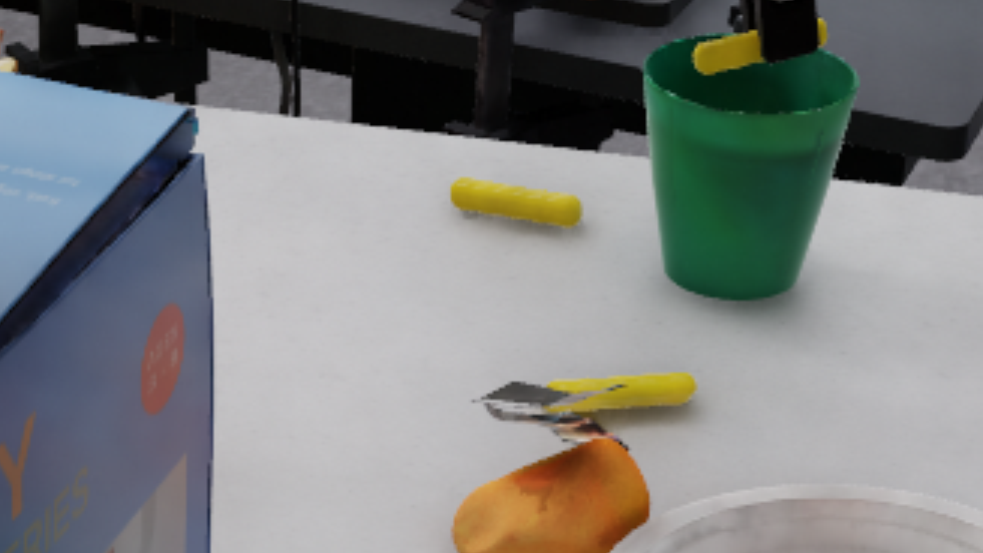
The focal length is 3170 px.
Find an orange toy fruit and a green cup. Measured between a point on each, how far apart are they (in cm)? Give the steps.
Orange toy fruit: at (500, 530), depth ≈ 98.0 cm
Green cup: at (713, 193), depth ≈ 115.3 cm
Offset in the image plane ≈ 11.4 cm
Depth offset = 115.3 - 98.0 = 17.3 cm
Straight-line distance = √(offset in the image plane² + depth offset²) = √(11.4² + 17.3²) = 20.7 cm
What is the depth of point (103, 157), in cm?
82.6
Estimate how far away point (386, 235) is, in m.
1.201
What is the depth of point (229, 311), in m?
1.133
